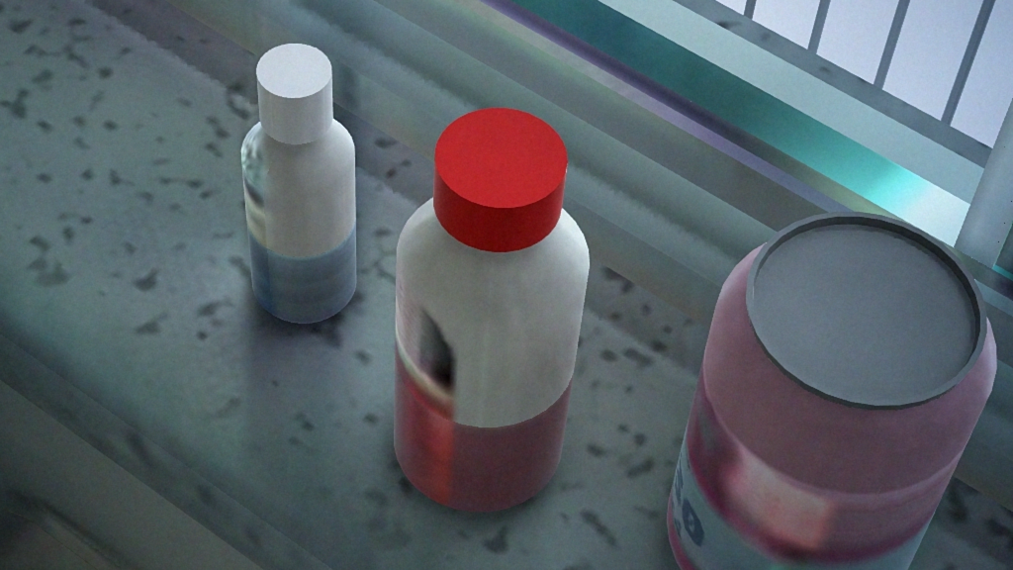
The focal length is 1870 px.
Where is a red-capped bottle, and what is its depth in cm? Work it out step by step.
Location: (499, 390)
Edge pixels: (394, 350), (574, 365)
Span in the image = √((574 − 394)² + (365 − 350)²) = 181 px
Real span ≈ 4.6 cm
Depth = focal length × real span ÷ span in the image = 1870 × 4.6 ÷ 181 = 47.5 cm
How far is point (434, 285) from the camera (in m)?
0.444
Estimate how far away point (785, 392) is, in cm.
41.5
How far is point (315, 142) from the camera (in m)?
0.497
